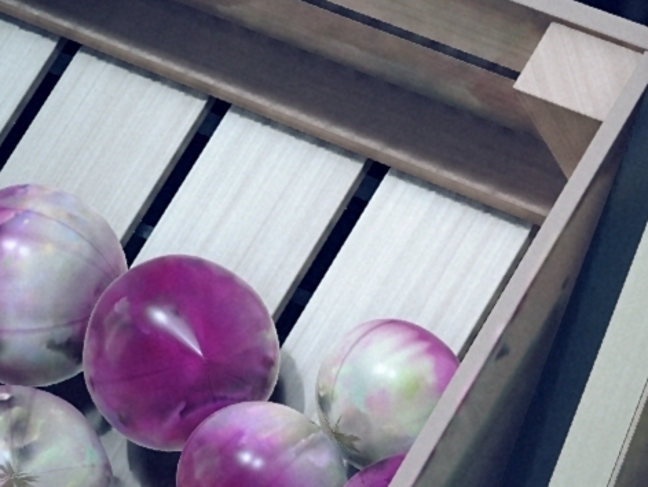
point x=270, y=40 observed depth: 131 centimetres
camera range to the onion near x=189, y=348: 120 centimetres
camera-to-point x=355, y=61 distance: 129 centimetres
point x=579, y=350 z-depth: 111 centimetres
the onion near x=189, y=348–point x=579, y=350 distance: 15 centimetres
